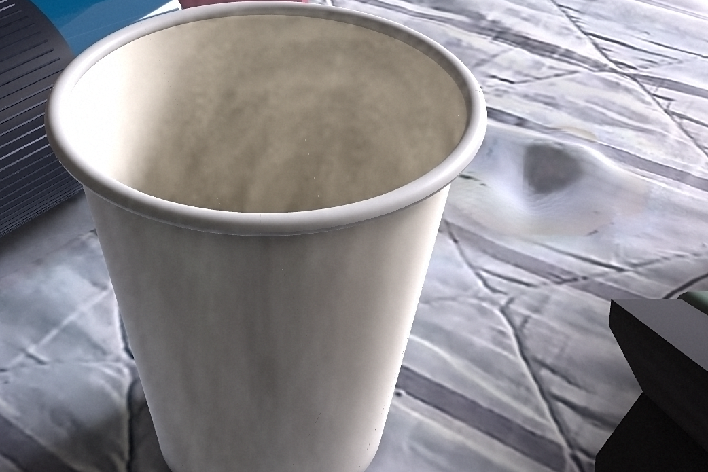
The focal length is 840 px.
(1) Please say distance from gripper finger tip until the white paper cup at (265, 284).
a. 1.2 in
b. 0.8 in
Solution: b
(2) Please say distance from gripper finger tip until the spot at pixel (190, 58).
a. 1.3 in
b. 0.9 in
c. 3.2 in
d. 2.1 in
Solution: c
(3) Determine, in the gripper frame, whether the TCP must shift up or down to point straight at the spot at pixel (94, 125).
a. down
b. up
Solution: b
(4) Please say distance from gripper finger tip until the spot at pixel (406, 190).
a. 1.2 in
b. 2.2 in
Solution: a
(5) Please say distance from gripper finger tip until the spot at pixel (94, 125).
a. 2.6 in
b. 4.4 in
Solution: a
